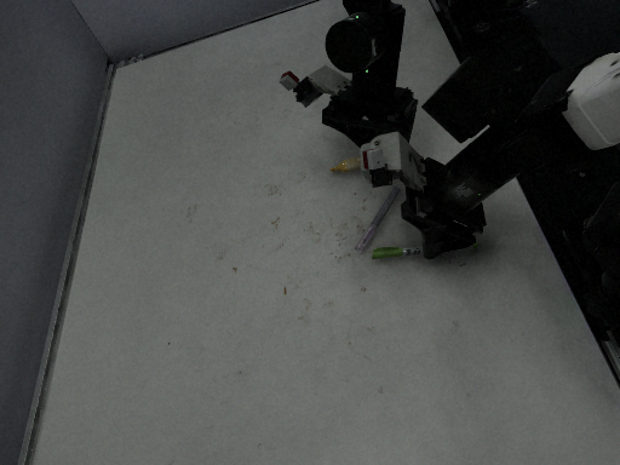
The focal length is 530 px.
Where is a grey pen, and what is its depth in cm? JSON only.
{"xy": [397, 189], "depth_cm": 77.2}
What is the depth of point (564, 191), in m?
0.70
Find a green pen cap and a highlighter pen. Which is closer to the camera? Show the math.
Green pen cap: at (390, 251), depth ~ 71.1 cm
Highlighter pen: at (356, 162), depth ~ 82.0 cm
Compare the depths: 71.1 < 82.0
Closer: green pen cap
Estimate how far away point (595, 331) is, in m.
0.59
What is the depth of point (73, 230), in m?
0.96
